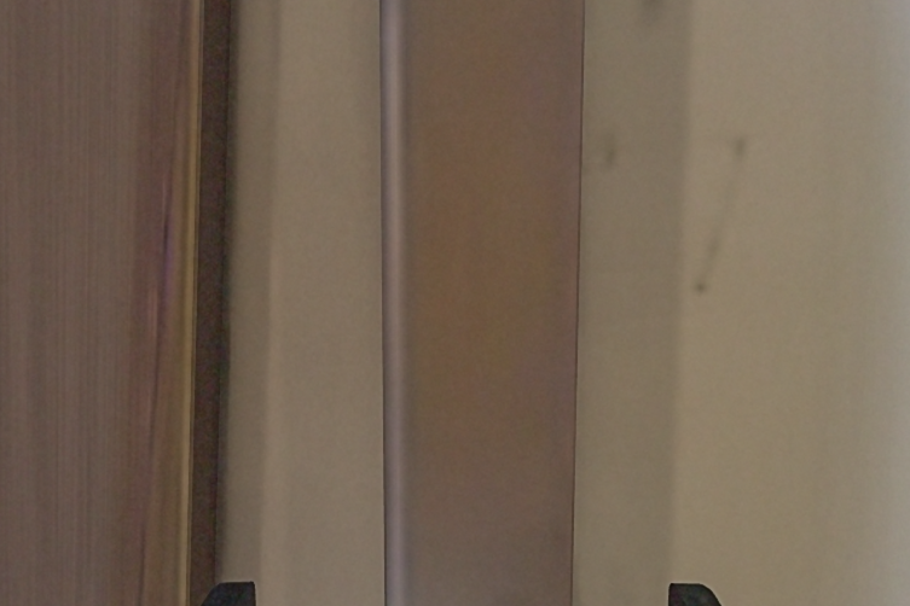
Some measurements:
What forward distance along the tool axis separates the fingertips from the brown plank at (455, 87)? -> 2.1 centimeters
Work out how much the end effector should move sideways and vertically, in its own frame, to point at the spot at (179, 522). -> left by 10.2 centimeters, down by 3.0 centimeters
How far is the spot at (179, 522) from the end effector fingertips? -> 12.0 centimeters
